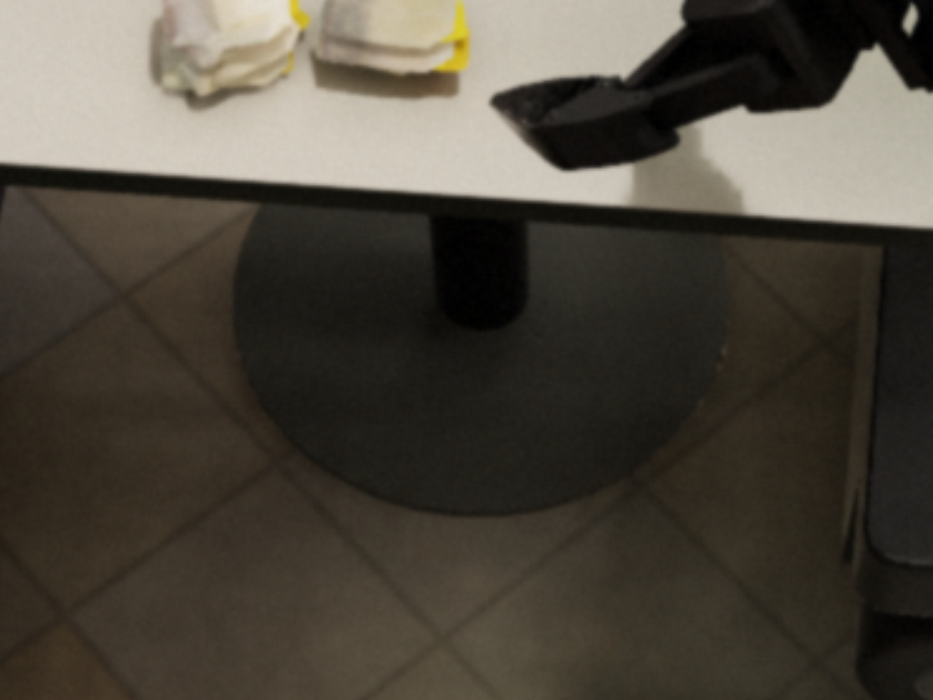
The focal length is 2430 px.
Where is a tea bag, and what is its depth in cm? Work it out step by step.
Pixel: (384, 3)
Edge pixels: (329, 6), (463, 15)
Size in pixels = √((463 - 329)² + (15 - 6)²) = 134 px
Real size ≈ 6.3 cm
Distance from the camera = focal length · real size / size in pixels = 2430 · 6.3 / 134 = 114.2 cm
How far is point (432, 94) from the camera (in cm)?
115.8
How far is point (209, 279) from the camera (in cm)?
195.8
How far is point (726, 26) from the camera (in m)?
0.93
